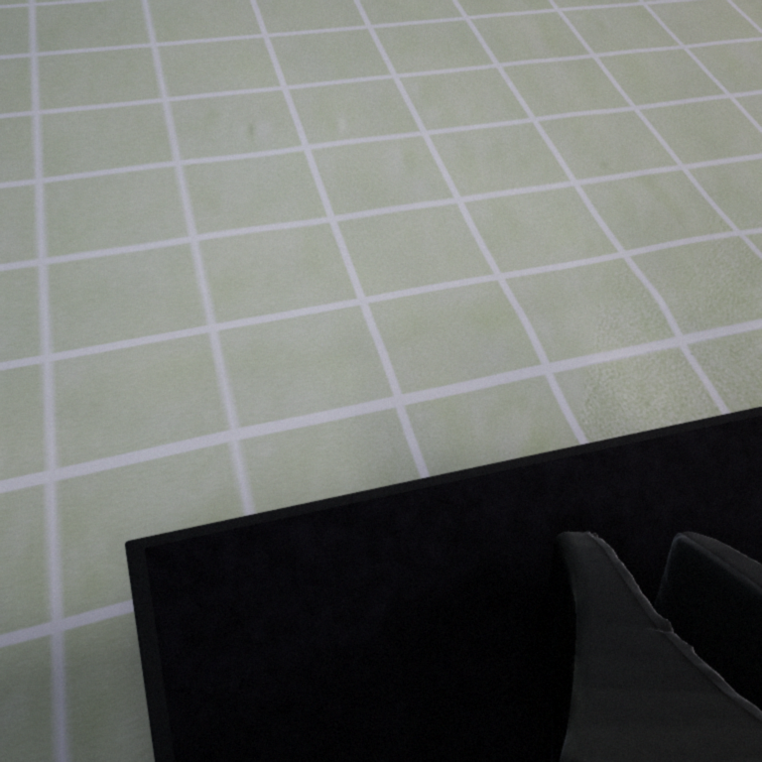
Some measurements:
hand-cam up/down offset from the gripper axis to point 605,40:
up: 12 centimetres
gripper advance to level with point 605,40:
25 centimetres
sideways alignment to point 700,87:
right: 10 centimetres
